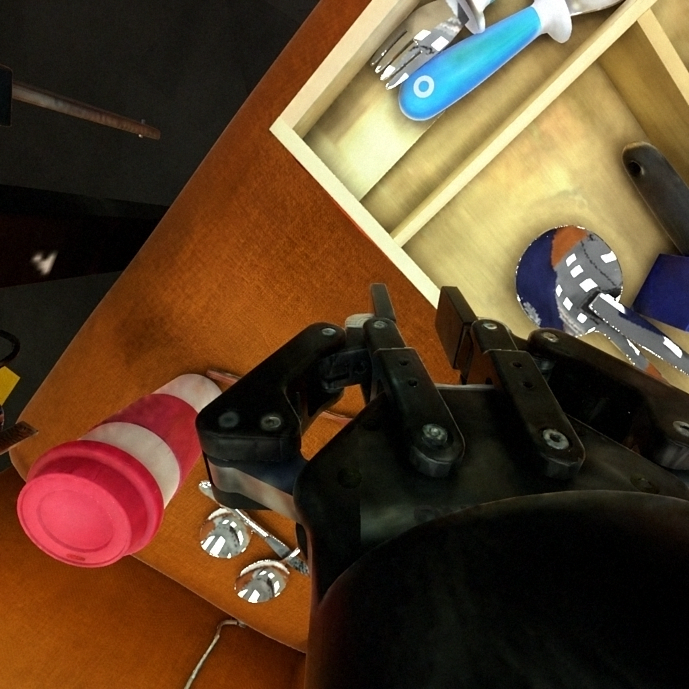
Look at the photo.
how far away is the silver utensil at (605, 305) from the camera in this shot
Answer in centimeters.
Approx. 22.5 centimeters
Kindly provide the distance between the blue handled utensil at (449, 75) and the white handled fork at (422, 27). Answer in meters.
Approx. 0.027 meters
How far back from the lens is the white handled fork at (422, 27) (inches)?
Approx. 7.1 inches
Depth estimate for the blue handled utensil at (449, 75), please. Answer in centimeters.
Approx. 18.3 centimeters
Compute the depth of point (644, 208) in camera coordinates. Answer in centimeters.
Approx. 21.7 centimeters
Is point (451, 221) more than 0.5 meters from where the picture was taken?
No
